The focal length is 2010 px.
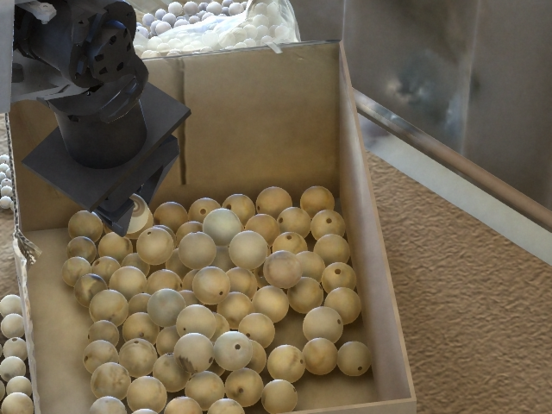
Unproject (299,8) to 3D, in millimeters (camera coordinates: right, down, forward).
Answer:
(22, -182, 1843)

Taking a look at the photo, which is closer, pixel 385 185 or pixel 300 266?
pixel 300 266

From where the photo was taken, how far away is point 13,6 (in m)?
1.215

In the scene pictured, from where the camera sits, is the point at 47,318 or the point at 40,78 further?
the point at 47,318

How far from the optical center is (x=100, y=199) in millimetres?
1348

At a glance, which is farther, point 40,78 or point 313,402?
point 313,402

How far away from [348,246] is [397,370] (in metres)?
0.256

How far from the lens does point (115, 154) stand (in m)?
1.348

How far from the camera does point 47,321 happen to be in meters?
1.571

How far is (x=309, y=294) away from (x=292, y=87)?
0.166m

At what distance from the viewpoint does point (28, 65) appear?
4.259ft

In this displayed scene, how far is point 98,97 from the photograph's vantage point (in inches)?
51.59

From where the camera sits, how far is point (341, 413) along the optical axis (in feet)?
4.233

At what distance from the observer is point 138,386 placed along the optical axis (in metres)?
1.482

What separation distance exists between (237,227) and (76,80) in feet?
1.154

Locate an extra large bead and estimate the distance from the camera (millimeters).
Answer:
(211, 280), 1540 millimeters

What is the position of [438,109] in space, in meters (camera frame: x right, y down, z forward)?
(0.148, -0.088, 1.825)

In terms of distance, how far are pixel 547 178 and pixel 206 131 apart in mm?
336
